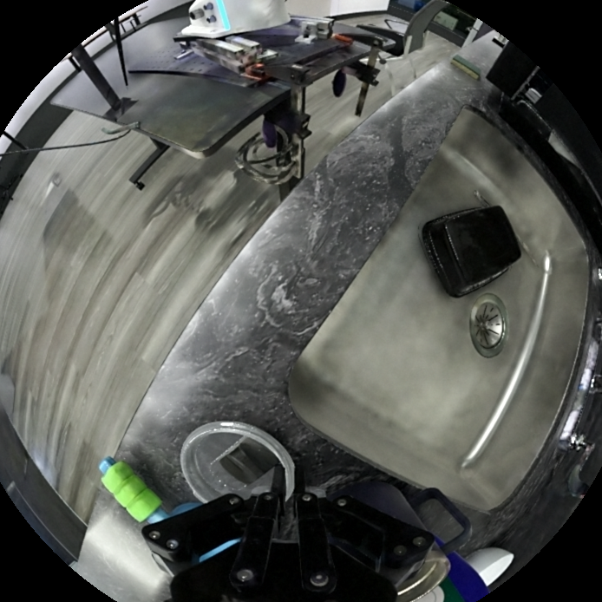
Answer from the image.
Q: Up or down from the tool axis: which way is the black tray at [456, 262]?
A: up
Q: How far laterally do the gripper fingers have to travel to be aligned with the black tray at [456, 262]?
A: 9.4 inches right
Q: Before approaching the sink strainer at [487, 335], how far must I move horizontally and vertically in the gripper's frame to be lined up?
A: 14.4 inches right; 3.6 inches up
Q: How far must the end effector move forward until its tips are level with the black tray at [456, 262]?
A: 5.0 inches
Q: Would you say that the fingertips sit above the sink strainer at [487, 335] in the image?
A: no
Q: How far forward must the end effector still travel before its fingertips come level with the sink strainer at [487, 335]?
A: 7.6 inches
